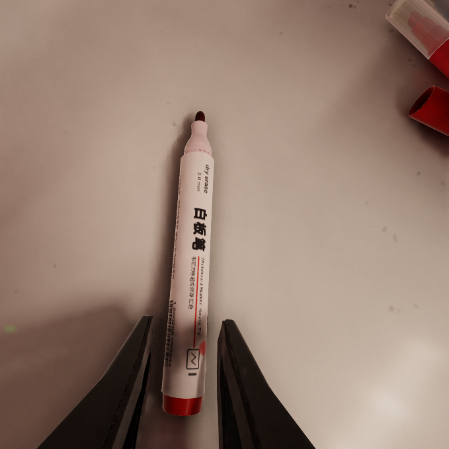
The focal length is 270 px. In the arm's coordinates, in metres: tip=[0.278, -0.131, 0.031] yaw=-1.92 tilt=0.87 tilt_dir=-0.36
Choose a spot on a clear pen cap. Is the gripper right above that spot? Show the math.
Clear pen cap: pixel (412, 26)
Spot straight below the gripper: (185, 328)
Offset right in the picture ≈ 0.119 m
Offset up in the picture ≈ 0.170 m
Picture right, in the arm's axes = (cos(yaw), sin(yaw)) = (cos(-1.92), sin(-1.92)) = (-0.342, -0.940)
Picture up, in the arm's axes = (-sin(yaw), cos(yaw)) = (0.940, -0.342)
Move = offset right × picture right + offset up × picture up = 0.119 × (-0.342, -0.940) + 0.170 × (0.940, -0.342) = (0.119, -0.170) m
Target = tip + move = (0.278, -0.131) + (0.119, -0.170) = (0.397, -0.301) m
Length of the move = √(0.119² + (-0.170)²) = 0.208 m
Lined up (within 0.02 m)? 0.208 ≥ 0.02, so no
